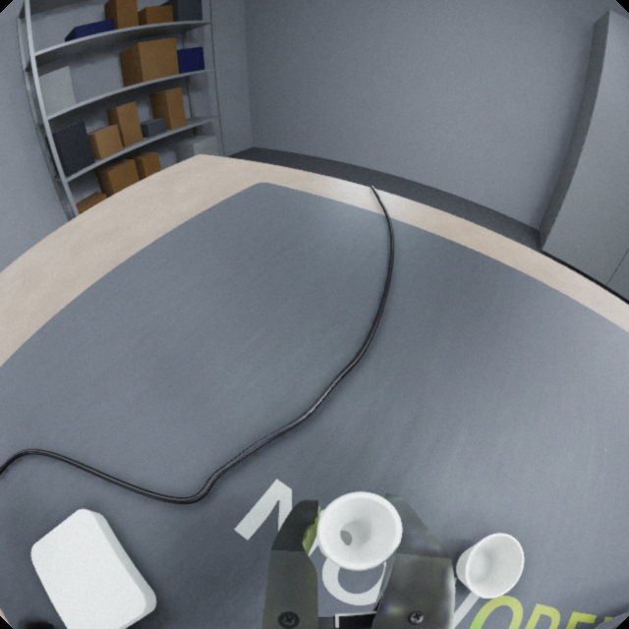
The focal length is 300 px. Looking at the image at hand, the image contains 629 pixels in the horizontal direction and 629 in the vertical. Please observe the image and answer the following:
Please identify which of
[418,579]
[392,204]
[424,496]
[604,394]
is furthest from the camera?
[392,204]

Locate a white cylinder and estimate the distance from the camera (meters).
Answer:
(371, 530), 0.066 meters

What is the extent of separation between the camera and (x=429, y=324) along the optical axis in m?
0.235

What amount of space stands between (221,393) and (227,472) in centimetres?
5.5

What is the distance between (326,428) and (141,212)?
413 millimetres

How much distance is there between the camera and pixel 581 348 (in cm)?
21.3

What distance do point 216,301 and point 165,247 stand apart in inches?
4.98

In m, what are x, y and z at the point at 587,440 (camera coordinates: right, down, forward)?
(0.214, 0.099, 0.151)

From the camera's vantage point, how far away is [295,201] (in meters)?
0.383

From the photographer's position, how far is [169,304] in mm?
250

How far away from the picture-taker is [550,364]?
20.3 cm

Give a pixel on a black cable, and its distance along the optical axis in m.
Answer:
(349,367), 0.202 m

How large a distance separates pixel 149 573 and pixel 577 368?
0.359 metres

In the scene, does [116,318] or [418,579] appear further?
[116,318]

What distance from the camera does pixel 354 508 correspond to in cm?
6.7

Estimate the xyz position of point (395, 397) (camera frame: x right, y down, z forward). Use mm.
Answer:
(54, 55, 190)

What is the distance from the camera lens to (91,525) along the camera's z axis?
0.354 ft

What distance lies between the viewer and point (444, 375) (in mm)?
201

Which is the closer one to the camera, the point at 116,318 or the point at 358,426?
the point at 358,426
